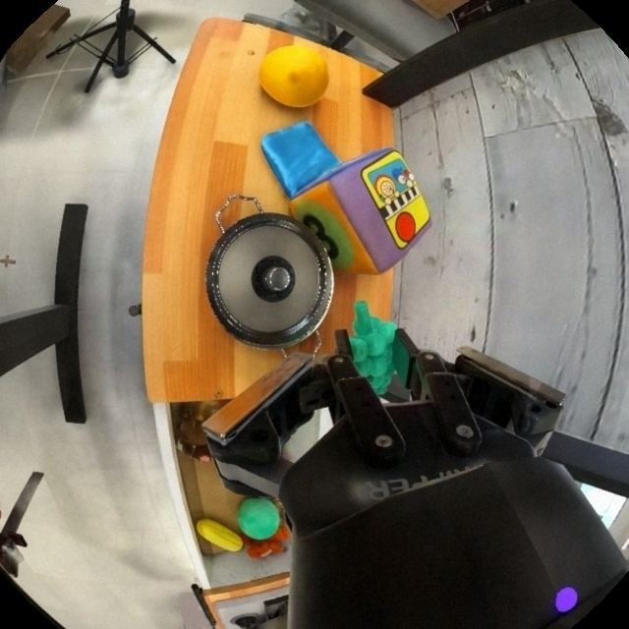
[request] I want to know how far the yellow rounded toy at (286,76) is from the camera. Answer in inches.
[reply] 6.7 in
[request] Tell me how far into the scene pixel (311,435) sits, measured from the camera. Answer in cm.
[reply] 30.5 cm
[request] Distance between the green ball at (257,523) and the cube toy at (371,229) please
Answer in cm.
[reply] 38.1 cm
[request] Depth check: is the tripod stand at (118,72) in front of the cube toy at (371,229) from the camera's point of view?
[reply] no
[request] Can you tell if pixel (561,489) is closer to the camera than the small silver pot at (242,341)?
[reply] yes
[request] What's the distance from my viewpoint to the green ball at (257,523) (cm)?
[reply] 30.1 cm
